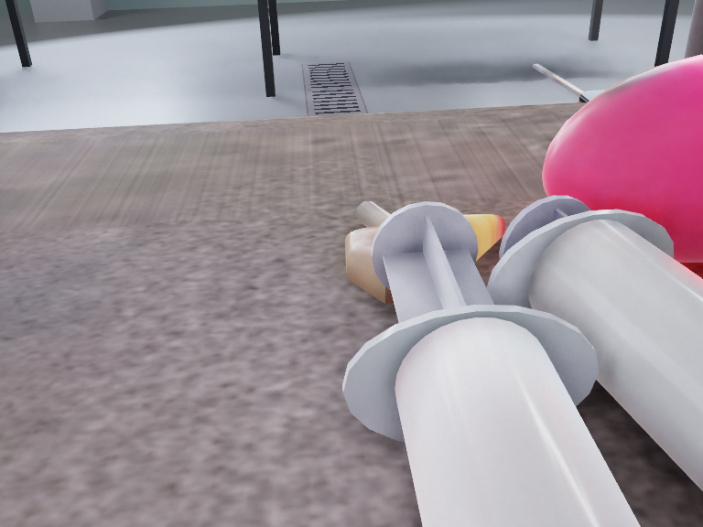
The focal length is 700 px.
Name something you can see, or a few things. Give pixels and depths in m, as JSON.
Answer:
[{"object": "white syringe", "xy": [527, 436], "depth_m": 0.109}]

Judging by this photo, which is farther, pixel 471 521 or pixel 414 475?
pixel 414 475

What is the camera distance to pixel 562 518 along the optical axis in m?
0.096

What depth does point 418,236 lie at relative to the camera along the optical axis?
0.635 feet

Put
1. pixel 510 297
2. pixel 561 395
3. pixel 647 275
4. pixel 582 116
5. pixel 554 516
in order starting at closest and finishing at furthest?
pixel 554 516 → pixel 561 395 → pixel 647 275 → pixel 510 297 → pixel 582 116

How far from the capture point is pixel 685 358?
13.4 centimetres

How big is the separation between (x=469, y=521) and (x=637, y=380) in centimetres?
5.9

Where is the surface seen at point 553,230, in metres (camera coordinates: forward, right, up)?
(0.173, 0.050, 0.008)

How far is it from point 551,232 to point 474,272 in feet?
0.075

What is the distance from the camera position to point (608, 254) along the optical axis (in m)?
0.162

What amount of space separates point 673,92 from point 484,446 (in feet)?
0.426

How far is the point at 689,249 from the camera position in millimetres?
201

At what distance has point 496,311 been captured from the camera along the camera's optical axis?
139 mm

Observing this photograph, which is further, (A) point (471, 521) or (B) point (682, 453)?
(B) point (682, 453)

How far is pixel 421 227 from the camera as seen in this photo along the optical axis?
192 millimetres

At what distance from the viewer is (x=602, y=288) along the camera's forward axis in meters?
0.156

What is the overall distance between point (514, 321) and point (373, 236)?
88 mm

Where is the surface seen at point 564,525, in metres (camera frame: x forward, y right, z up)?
(0.095, 0.029, -0.035)
